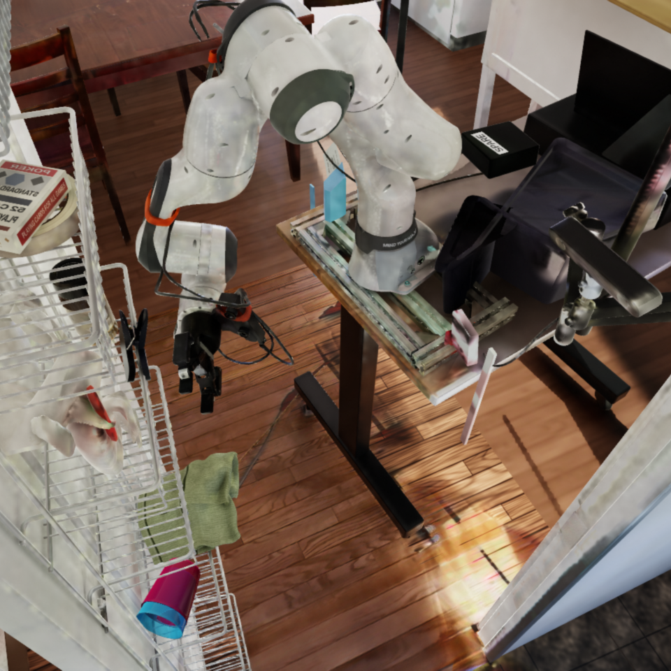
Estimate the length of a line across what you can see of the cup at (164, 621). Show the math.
Physical size ≈ 7.3 cm
Edge pixels: (140, 609), (183, 631)
Size in the image = √((183 − 140)² + (631 − 609)²) = 48 px
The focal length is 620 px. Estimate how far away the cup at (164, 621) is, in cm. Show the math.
Distance from the camera = focal length × physical size / size in the image = 620 × 7.3 / 48 = 94.3 cm
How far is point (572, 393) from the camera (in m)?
2.115
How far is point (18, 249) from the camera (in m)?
0.497
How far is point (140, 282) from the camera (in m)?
2.563
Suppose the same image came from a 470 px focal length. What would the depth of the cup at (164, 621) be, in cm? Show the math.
Distance from the camera = focal length × physical size / size in the image = 470 × 7.3 / 48 = 71.5 cm
